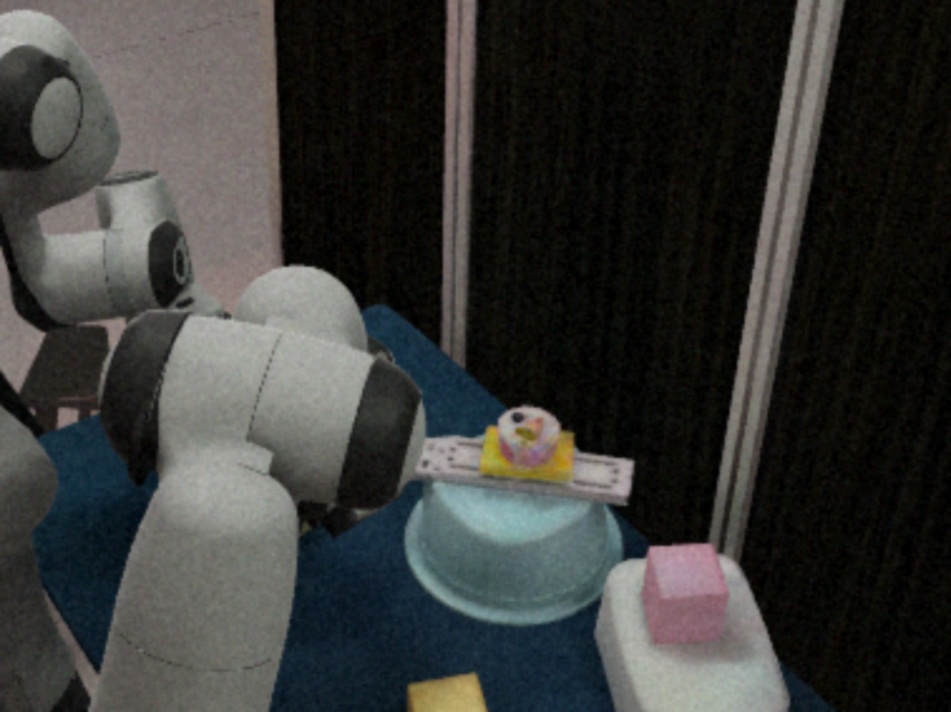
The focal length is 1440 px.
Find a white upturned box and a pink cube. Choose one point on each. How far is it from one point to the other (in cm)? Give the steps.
White upturned box: at (660, 708), depth ≈ 139.8 cm
Pink cube: at (670, 589), depth ≈ 142.7 cm
Offset in the image plane ≈ 10.9 cm
Depth offset = 142.7 - 139.8 = 2.9 cm
Straight-line distance = √(offset in the image plane² + depth offset²) = √(10.9² + 2.9²) = 11.3 cm
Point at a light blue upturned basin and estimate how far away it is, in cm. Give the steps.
Location: (569, 547)
Edge pixels: (504, 623), (520, 493)
Span in pixels = √((520 - 504)² + (623 - 493)²) = 131 px
Actual span ≈ 14.4 cm
Distance = focal length × actual span / span in pixels = 1440 × 14.4 / 131 = 158.3 cm
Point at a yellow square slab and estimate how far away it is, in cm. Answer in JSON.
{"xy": [559, 464], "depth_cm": 162.0}
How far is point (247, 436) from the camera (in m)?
0.93
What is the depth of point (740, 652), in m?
1.46
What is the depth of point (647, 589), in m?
1.48
